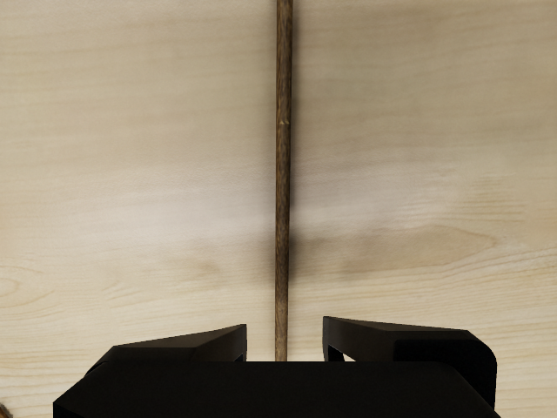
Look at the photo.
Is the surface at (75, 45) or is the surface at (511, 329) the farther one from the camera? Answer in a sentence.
The surface at (511, 329) is further away.
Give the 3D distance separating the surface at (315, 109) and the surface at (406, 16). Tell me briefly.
Roughly 41 millimetres.
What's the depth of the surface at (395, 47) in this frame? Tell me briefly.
Maybe 107 millimetres.
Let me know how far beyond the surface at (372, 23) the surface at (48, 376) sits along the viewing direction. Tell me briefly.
79 millimetres.
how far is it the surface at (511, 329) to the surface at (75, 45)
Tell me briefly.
Roughly 234 millimetres.
